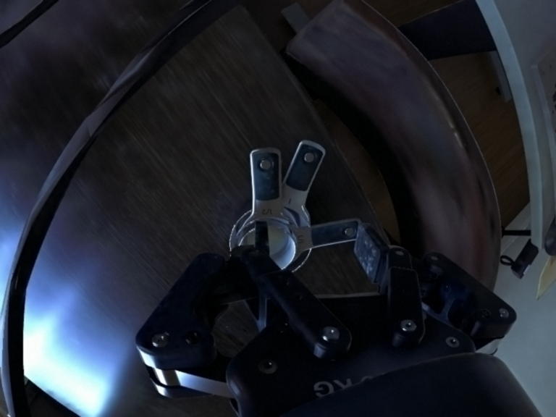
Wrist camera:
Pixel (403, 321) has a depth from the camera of 7.2 cm.
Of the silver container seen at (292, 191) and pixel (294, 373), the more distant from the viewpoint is the silver container seen at (292, 191).
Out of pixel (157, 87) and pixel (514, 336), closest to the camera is pixel (157, 87).
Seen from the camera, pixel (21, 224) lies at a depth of 27.0 cm.
